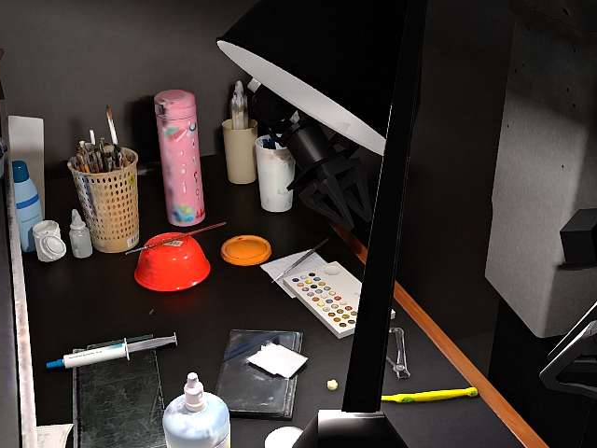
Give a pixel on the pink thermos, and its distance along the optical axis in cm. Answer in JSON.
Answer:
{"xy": [188, 191], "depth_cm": 119.0}

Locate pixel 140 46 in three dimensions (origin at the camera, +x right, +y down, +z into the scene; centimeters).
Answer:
(-31.5, -35.4, 143.5)

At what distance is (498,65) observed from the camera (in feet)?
5.820

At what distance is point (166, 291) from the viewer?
104.8cm

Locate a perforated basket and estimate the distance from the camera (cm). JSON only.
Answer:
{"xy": [109, 203], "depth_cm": 109.4}

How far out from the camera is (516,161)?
0.951m

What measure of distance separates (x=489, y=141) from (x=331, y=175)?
1014 millimetres

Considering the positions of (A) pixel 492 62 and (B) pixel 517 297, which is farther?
(A) pixel 492 62

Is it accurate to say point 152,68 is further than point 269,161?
Yes

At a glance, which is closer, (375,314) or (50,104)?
(375,314)

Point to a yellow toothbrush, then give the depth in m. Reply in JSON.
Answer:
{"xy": [407, 399], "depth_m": 0.835}

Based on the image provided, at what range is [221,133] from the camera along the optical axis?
5.197 ft

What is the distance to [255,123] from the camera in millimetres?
1344

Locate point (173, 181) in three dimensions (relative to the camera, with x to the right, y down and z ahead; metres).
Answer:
(-0.206, -0.070, 1.179)

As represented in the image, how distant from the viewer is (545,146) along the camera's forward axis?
34.54 inches

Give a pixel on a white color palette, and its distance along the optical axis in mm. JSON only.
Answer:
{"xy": [312, 290], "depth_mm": 1027}

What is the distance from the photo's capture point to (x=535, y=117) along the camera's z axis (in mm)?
890

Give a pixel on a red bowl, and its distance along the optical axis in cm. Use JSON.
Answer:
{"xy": [176, 266], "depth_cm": 104.4}

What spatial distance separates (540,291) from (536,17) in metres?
0.347

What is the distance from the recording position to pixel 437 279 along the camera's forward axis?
2033 millimetres

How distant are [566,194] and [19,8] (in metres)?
1.025

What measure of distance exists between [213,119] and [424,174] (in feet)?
1.944
